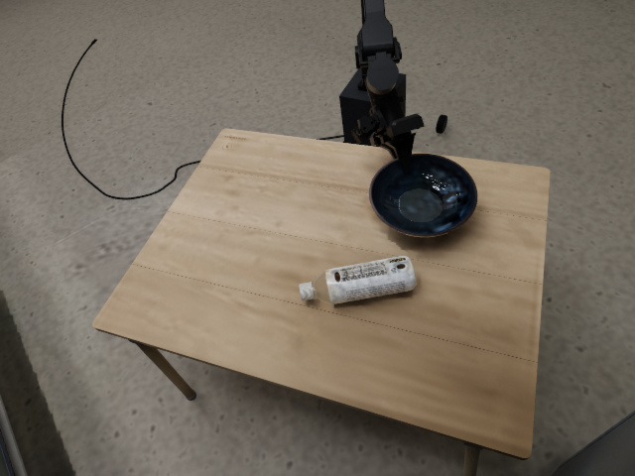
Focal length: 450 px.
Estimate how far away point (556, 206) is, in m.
1.463
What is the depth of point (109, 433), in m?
1.215
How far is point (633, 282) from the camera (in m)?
1.271
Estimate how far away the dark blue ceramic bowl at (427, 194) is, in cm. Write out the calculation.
Actual size ≈ 20.5 cm
Edge pixels: (369, 195), (477, 195)
Apparent size = 477 − 369 = 108 px
Distance from the camera = focal length × actual size / apparent size = 450 × 20.5 / 108 = 85.4 cm
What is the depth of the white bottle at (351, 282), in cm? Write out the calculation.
Actual size ≈ 18.6 cm
Edge pixels: (312, 290), (415, 271)
Apparent size = √((415 − 312)² + (290 − 271)²) = 105 px
Distance from the camera = focal length × actual size / apparent size = 450 × 18.6 / 105 = 79.7 cm
